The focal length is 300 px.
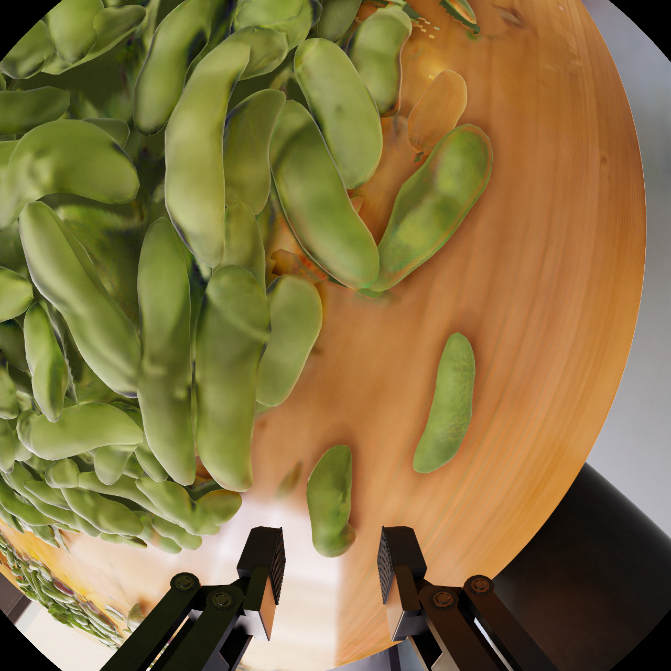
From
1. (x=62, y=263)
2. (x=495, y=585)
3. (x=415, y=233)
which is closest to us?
(x=62, y=263)

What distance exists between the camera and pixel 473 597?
4.2cm

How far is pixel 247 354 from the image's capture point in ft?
0.181

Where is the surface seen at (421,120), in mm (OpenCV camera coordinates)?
(22, -56, 61)

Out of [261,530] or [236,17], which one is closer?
[236,17]

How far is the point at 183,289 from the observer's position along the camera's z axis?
0.155ft

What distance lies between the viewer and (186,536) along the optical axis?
0.079m

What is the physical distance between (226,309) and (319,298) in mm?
22

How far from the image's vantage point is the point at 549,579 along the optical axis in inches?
3.35

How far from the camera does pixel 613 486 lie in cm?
11.8

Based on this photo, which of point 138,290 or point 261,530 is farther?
point 261,530

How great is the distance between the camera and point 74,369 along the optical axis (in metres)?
0.051

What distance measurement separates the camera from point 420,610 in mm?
43

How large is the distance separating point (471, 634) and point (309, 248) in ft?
0.289

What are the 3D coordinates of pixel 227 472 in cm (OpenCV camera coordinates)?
(-2.5, 3.1, 6.0)

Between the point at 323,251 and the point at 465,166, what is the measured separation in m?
0.040

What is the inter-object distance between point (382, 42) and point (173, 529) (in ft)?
0.532
